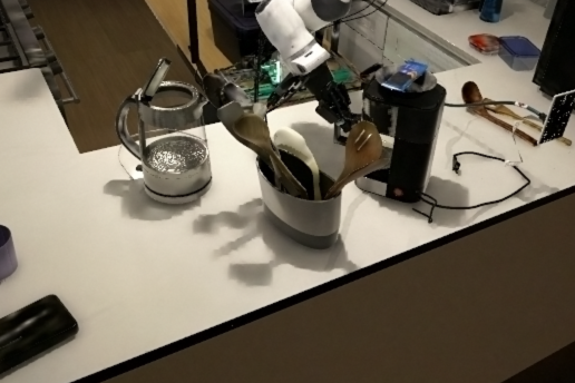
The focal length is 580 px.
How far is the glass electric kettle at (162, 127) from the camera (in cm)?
126.4
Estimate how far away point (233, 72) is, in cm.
212.8
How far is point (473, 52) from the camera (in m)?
2.059
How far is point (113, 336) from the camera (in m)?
1.008
